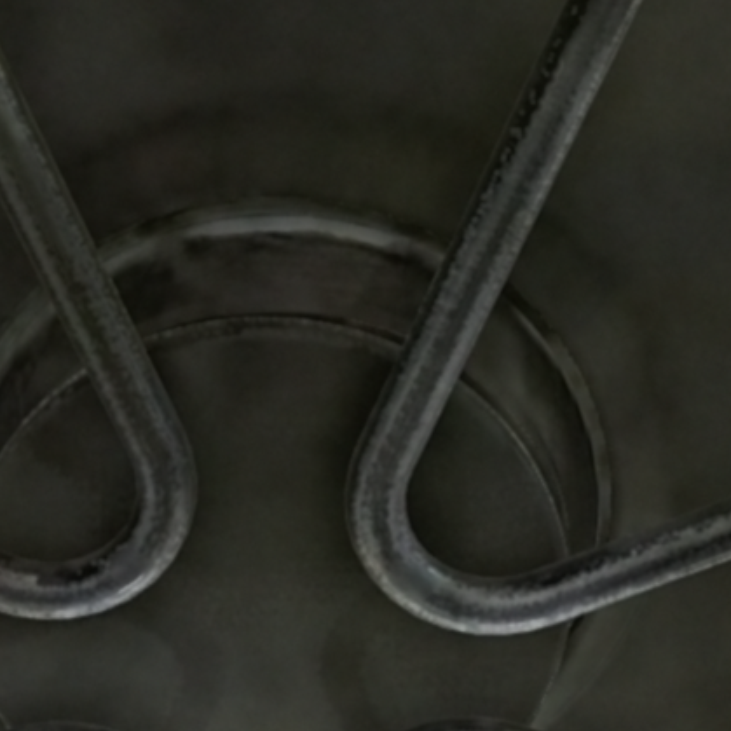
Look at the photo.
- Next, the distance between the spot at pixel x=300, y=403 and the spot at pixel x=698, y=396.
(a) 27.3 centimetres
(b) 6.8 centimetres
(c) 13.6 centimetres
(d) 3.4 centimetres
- (b)
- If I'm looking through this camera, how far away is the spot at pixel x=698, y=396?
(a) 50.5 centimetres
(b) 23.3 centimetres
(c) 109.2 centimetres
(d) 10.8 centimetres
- (b)
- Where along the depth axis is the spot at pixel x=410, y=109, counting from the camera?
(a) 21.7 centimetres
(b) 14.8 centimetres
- (a)
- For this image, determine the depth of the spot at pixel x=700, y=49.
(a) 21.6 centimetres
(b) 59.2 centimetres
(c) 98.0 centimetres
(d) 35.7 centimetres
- (a)
